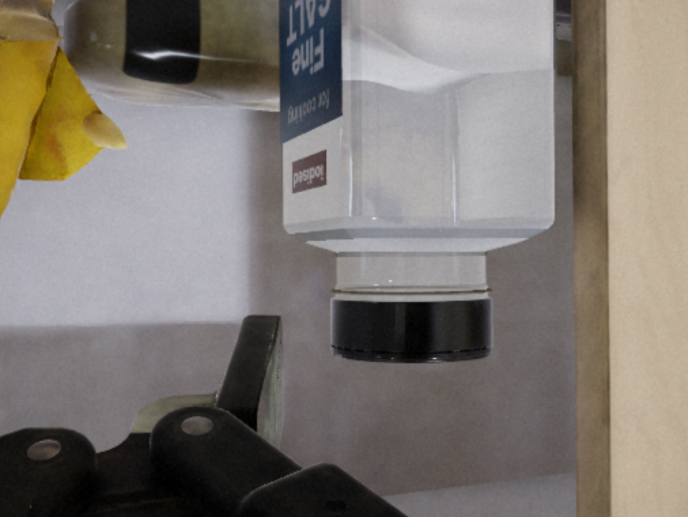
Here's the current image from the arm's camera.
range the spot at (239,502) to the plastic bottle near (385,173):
16.2 cm
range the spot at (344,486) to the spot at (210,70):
33.8 cm
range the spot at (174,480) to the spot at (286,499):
2.2 cm
